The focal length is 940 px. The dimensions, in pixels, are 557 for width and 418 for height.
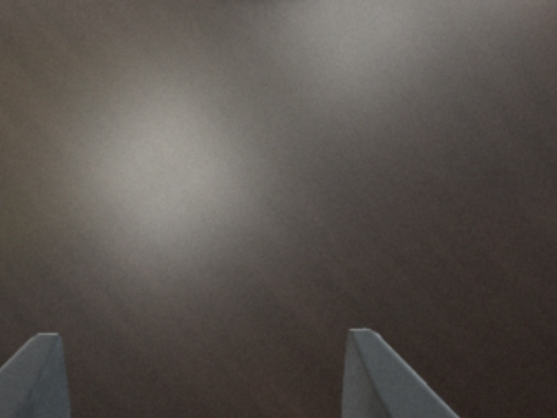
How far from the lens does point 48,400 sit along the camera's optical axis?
10.1 centimetres

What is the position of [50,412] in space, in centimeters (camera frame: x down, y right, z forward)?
(2.2, -2.5, 10.3)

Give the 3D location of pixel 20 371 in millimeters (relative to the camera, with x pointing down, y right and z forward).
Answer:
(17, -27, 97)

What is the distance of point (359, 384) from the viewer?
10.3 cm

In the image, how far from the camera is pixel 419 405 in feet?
0.295

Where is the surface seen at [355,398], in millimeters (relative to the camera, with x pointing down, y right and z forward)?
(21, 9, 106)

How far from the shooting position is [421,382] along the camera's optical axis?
0.096 meters

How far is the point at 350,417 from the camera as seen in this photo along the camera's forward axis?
0.111 meters

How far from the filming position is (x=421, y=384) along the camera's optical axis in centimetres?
9.5

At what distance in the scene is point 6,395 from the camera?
91 mm

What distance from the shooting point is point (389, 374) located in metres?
0.097

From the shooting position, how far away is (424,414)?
3.47 inches
